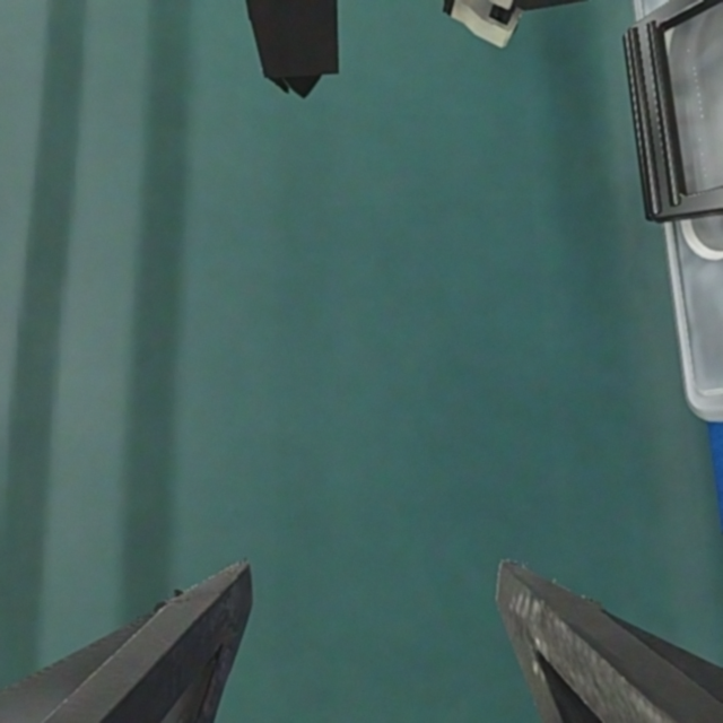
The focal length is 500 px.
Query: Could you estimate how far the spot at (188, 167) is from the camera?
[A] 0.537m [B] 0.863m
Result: A
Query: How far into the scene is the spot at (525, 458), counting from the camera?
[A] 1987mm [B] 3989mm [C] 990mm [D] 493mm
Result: D
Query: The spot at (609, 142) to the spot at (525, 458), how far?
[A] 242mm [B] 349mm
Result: B
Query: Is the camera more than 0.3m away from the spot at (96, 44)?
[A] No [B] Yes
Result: B
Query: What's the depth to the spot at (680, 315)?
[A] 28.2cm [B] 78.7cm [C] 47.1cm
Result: A
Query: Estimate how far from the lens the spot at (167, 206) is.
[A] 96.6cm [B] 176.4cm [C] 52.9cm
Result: C
